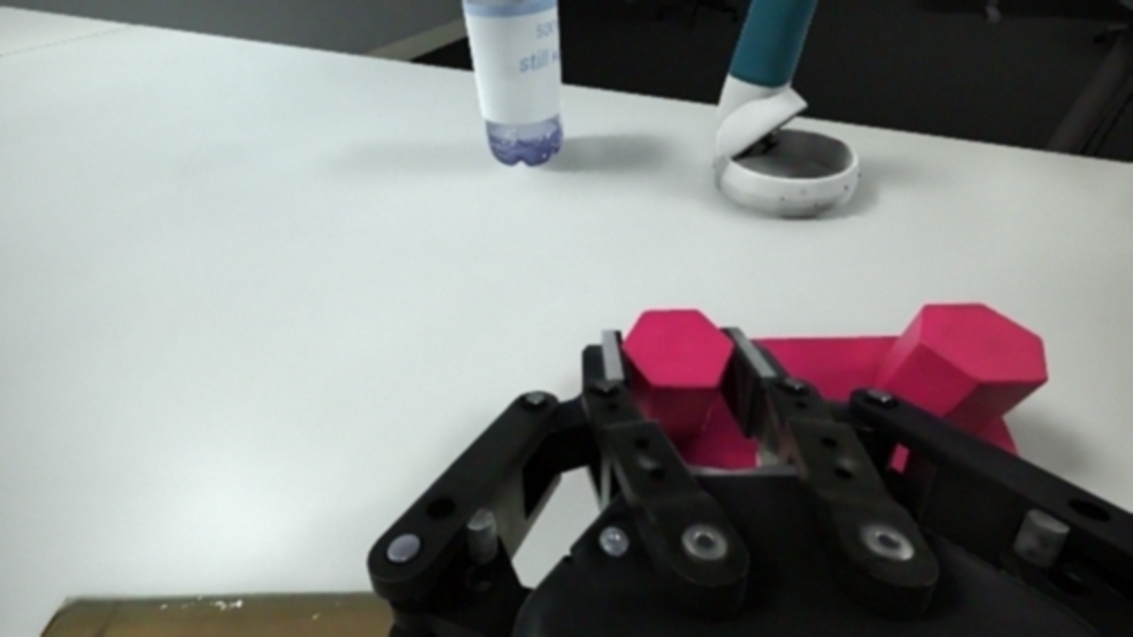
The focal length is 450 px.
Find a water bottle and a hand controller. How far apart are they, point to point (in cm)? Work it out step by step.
Water bottle: pixel (528, 80), depth ~ 30.6 cm
Hand controller: pixel (740, 105), depth ~ 29.0 cm
Gap in the image plane ~ 14.1 cm
Depth gap = 30.6 - 29.0 = 1.6 cm
Straight-line distance = sqrt(gap in the image plane**2 + depth gap**2) = sqrt(14.1**2 + 1.6**2) = 14.2 cm
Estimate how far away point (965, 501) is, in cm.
9.2
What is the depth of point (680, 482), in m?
0.082
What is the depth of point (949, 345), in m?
0.142
